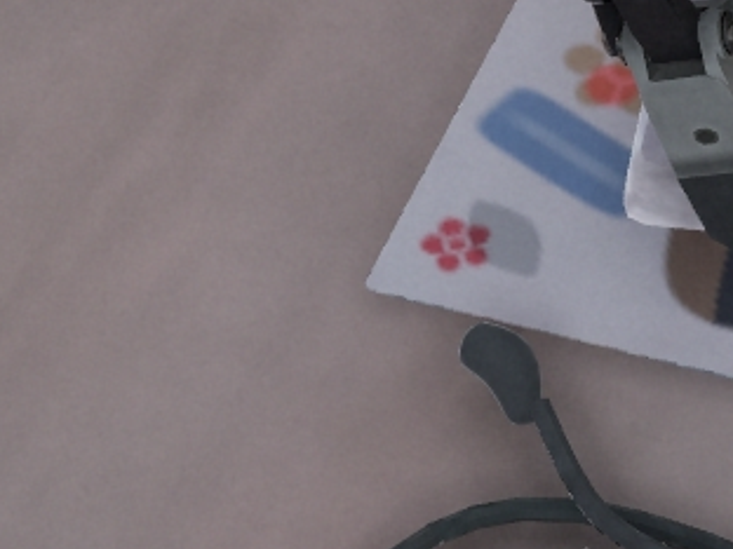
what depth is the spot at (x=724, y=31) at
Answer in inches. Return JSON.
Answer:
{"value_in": 43}
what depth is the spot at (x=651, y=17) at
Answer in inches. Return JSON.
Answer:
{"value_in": 43}
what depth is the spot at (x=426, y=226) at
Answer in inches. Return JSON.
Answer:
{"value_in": 46}
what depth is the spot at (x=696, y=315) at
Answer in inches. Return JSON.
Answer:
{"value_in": 46}
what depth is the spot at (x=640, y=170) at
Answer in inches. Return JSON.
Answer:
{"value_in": 45}
